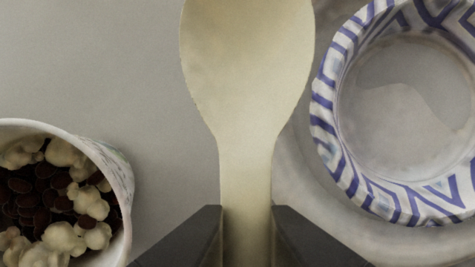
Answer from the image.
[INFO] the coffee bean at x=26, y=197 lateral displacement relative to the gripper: 10.8 cm left
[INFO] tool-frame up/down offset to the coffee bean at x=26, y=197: 4.6 cm down
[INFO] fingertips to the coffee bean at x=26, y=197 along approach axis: 11.1 cm
